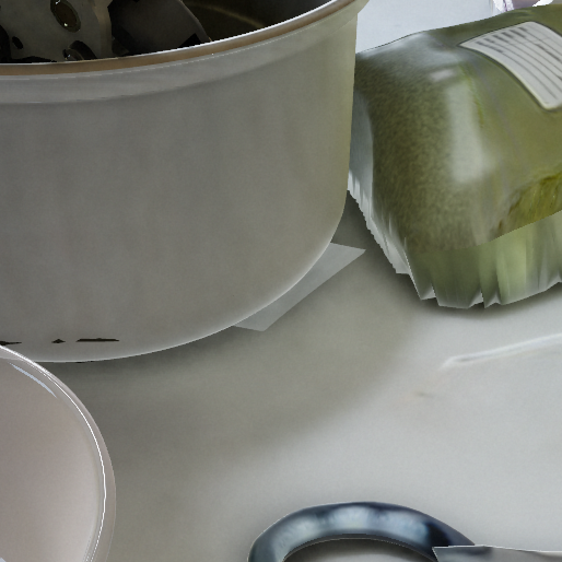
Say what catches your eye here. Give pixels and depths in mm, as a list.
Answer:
- large green filled bag (548,184): 443 mm

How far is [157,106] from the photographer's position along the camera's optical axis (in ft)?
1.156

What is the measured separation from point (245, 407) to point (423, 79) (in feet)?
0.525

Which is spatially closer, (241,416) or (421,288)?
(241,416)

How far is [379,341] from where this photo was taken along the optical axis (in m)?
0.438

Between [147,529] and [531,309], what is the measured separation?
18.4 cm

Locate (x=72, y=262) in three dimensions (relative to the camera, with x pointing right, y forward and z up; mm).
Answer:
(-68, 376, 6)

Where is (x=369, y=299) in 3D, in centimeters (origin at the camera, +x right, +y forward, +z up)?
(3.5, 46.1, -0.7)

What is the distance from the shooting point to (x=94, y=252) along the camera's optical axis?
37.5cm

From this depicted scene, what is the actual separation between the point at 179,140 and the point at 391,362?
12.3 cm

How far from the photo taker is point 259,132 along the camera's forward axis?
14.93 inches

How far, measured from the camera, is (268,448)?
1.274ft

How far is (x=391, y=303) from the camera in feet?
1.504

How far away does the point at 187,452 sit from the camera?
0.387 m

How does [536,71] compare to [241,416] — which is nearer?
[241,416]

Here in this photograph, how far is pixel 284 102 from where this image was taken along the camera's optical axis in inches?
15.04

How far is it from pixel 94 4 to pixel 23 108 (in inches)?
1.72

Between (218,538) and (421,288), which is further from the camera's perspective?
(421,288)
